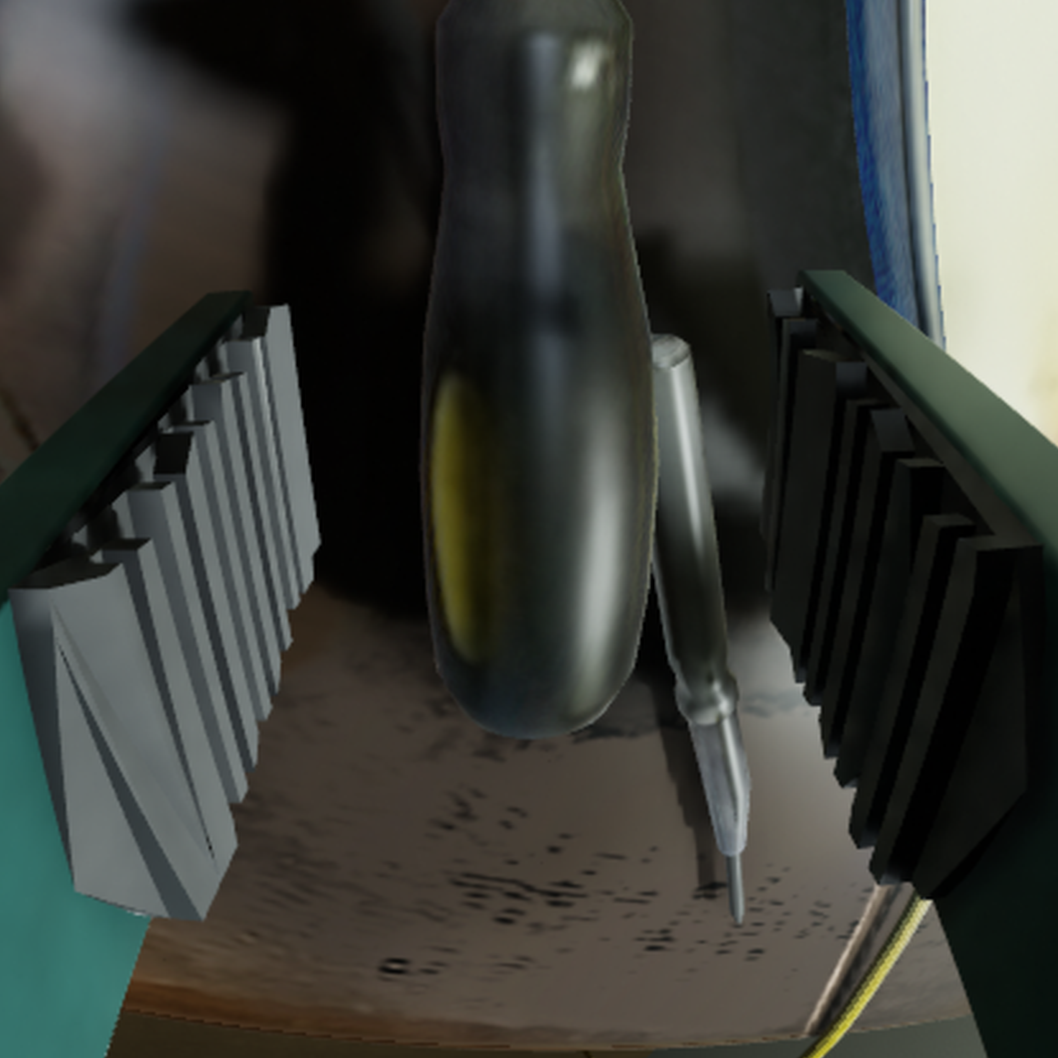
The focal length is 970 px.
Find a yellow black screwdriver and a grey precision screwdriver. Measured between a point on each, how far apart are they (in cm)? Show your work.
Yellow black screwdriver: pixel (500, 401), depth ≈ 9.5 cm
Grey precision screwdriver: pixel (697, 572), depth ≈ 12.8 cm
Difference across the image ≈ 3.5 cm
Depth difference = 12.8 − 9.5 = 3.3 cm
Total distance = √(difference across the image² + depth difference²) = √(3.5² + 3.3²) = 4.8 cm
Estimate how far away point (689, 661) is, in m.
0.136
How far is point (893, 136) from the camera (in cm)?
8.0
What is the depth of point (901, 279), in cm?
8.8
